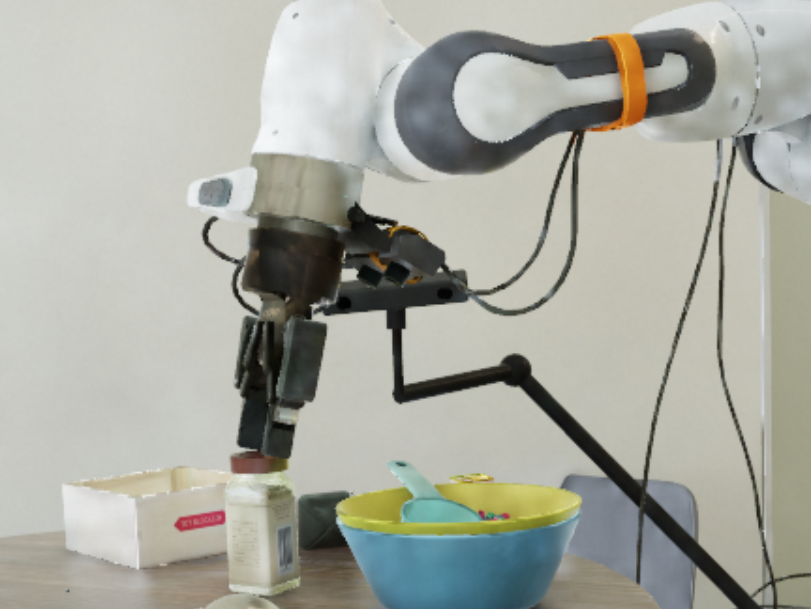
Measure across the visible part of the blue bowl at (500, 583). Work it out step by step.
Actual size ≈ 13.7 cm
Edges: (362, 570), (558, 563)
Size in the image = sqrt((558 - 362)^2 + (570 - 563)^2) = 196 px
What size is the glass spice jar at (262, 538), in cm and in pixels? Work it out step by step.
Actual size ≈ 9.3 cm
Edges: (259, 473), (265, 595)
Size in the image = sqrt((265 - 259)^2 + (595 - 473)^2) = 122 px
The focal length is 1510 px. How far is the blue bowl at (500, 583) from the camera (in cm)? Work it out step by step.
Distance = focal length * actual size / size in the image = 1510 * 13.7 / 196 = 105.5 cm
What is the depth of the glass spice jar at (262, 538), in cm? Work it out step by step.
Distance = focal length * actual size / size in the image = 1510 * 9.3 / 122 = 115.1 cm
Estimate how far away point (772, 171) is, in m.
1.323
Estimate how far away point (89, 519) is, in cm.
133.8
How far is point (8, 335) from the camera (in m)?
2.522
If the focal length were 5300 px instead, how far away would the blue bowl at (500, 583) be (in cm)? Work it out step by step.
Distance = focal length * actual size / size in the image = 5300 * 13.7 / 196 = 370.5 cm
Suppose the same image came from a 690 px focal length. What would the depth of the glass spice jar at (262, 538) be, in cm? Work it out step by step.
Distance = focal length * actual size / size in the image = 690 * 9.3 / 122 = 52.6 cm
